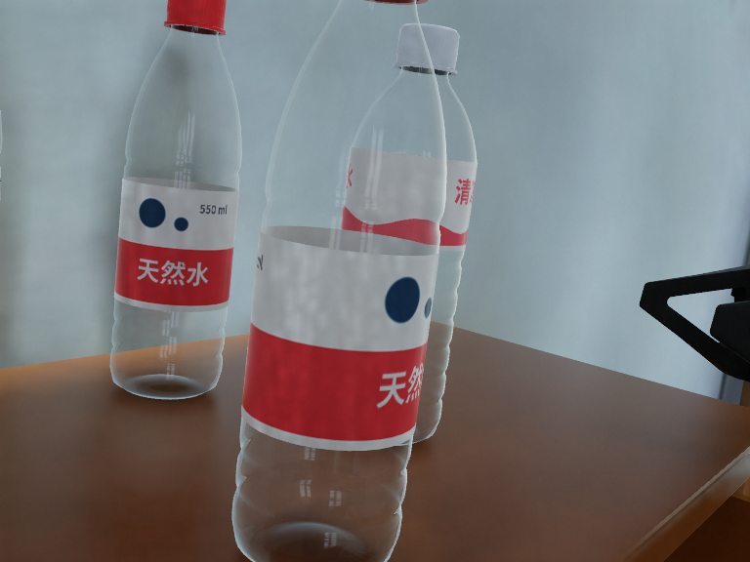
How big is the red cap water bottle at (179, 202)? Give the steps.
Real span ≈ 20.0 cm
Endpoints: (164, 398), (193, 26)
Span in pixels = √((193 − 164)² + (398 − 26)²) = 373 px
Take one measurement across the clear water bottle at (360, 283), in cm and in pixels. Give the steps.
Real span ≈ 6.1 cm
Endpoints: (254, 271), (434, 292)
Span in pixels = √((434 − 254)² + (292 − 271)²) = 181 px
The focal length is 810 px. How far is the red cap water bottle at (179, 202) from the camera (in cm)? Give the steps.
Depth = focal length × real span ÷ span in pixels = 810 × 20.0 ÷ 373 = 43.4 cm
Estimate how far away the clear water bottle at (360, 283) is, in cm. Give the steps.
Depth = focal length × real span ÷ span in pixels = 810 × 6.1 ÷ 181 = 27.3 cm
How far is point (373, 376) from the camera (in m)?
0.265
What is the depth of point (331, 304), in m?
0.258
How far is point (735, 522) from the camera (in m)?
0.546
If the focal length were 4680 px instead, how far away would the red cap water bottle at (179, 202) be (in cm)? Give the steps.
Depth = focal length × real span ÷ span in pixels = 4680 × 20.0 ÷ 373 = 250.9 cm
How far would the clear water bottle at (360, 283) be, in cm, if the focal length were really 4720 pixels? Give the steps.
Depth = focal length × real span ÷ span in pixels = 4720 × 6.1 ÷ 181 = 159.1 cm
